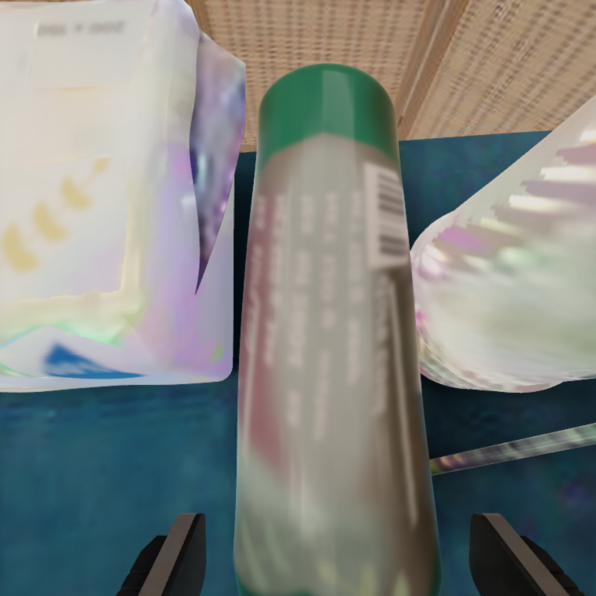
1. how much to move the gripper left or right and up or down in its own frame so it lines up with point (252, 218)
28 mm to the left / 100 mm up
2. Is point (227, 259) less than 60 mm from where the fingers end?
no
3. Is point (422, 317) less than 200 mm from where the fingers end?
yes
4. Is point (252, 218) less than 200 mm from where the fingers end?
yes
